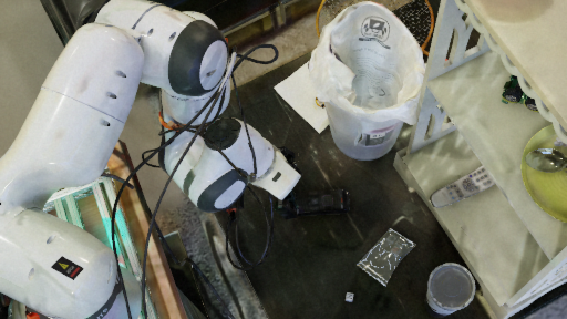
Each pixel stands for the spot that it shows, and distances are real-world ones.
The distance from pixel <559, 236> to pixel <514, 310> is 35 cm.
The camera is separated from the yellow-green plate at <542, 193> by 113 cm.
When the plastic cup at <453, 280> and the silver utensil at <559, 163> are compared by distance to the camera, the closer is the silver utensil.
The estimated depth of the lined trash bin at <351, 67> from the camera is 151 cm.
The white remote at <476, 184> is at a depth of 145 cm.
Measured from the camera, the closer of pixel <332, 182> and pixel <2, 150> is pixel <332, 182>.
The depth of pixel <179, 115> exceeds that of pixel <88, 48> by 27 cm.
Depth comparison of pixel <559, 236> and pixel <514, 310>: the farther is pixel <514, 310>.
